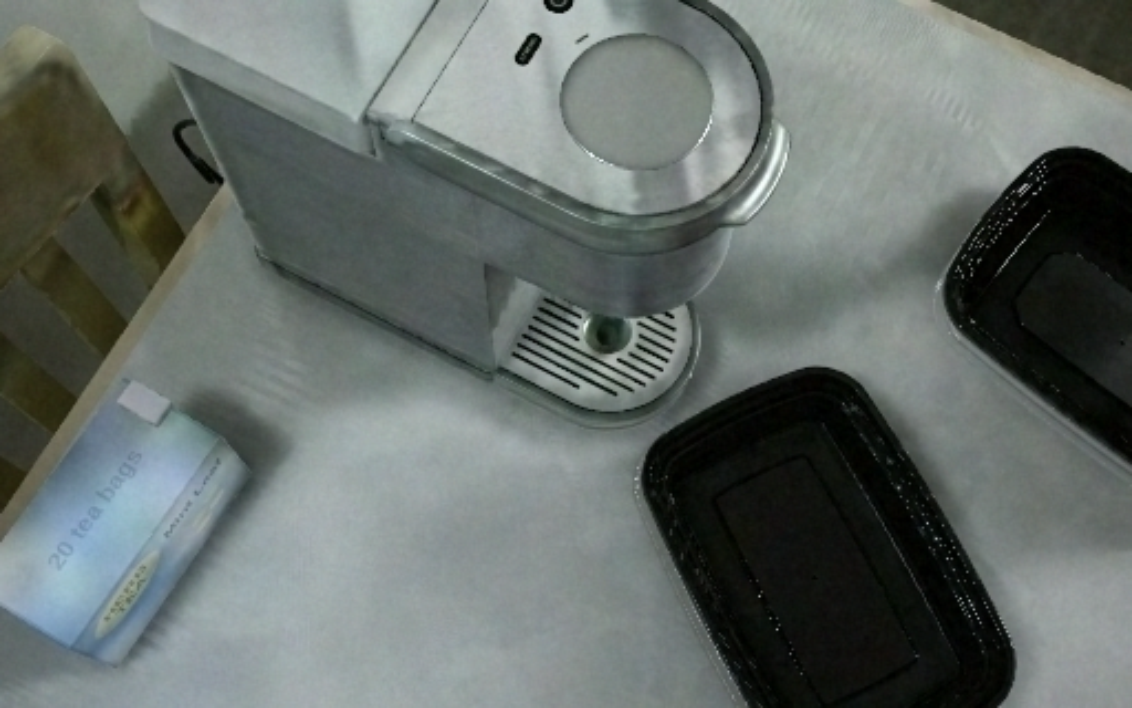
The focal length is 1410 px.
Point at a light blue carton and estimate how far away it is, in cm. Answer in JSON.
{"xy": [158, 516], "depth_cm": 73.9}
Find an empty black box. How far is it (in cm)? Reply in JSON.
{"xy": [766, 474], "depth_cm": 82.7}
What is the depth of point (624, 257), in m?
0.59
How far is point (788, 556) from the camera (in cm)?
81.1
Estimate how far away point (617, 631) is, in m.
0.81
